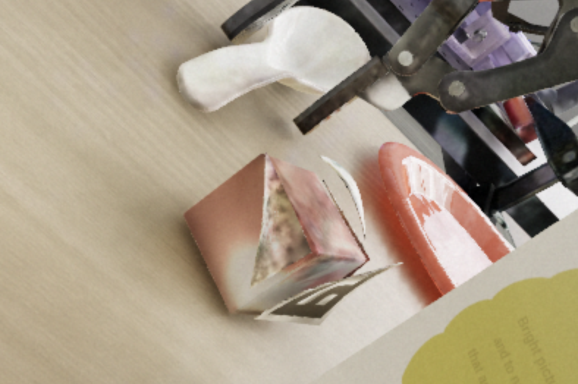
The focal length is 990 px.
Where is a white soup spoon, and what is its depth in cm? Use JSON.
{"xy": [310, 44], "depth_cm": 41.5}
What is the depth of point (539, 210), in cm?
72.0
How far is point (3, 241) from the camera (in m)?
0.188
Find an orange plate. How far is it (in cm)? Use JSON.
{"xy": [449, 217], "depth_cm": 44.4}
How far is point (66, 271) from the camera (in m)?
0.197
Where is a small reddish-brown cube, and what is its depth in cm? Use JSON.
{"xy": [245, 222], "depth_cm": 23.8}
